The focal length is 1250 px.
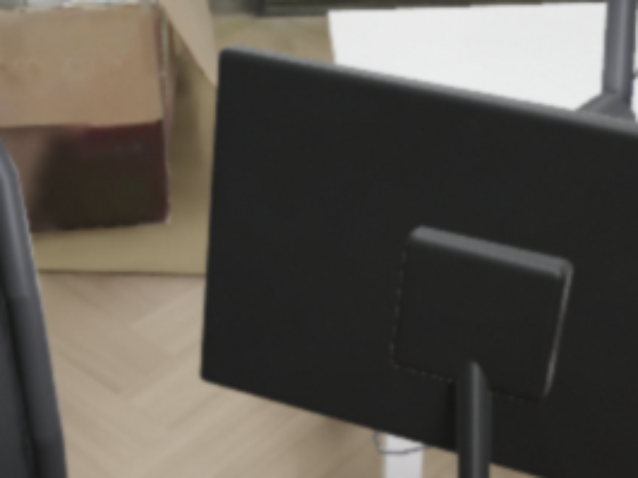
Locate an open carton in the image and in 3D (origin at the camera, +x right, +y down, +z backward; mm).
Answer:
[49,42], at (-511, -371, -2422)

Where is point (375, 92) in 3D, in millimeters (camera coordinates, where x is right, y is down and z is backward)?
(31, -79, -686)

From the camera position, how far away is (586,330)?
676 millimetres

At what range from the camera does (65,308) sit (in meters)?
2.490

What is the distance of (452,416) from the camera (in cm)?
72.4

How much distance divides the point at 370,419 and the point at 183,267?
1855mm

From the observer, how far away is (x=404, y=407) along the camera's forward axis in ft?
2.412

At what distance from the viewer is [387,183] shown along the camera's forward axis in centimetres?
69.8

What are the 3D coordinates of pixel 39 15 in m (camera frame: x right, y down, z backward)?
(-0.522, -0.415, -2.394)

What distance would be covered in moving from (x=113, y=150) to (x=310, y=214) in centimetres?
191.8

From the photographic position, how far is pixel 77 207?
2.661m

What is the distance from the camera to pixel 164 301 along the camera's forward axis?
2.503 m

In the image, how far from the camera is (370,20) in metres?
1.843
